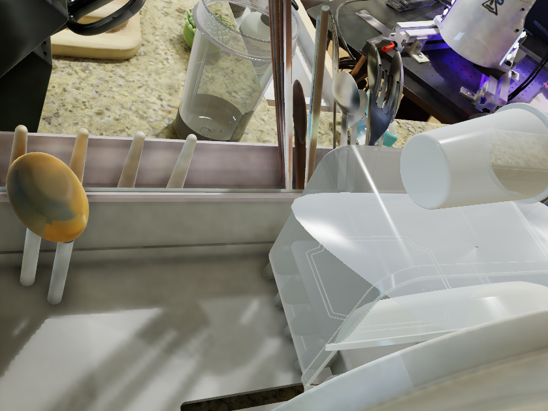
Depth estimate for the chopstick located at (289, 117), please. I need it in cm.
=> 47.2 cm
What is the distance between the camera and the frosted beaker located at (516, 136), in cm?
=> 40.9 cm
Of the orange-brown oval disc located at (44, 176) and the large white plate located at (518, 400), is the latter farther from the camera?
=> no
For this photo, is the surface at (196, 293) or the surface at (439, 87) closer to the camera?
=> the surface at (196, 293)
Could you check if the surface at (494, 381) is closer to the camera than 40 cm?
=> yes
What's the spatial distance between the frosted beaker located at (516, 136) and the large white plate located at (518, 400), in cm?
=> 19.4 cm
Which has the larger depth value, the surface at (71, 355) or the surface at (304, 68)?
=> the surface at (304, 68)
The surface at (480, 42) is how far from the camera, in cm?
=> 116.1 cm
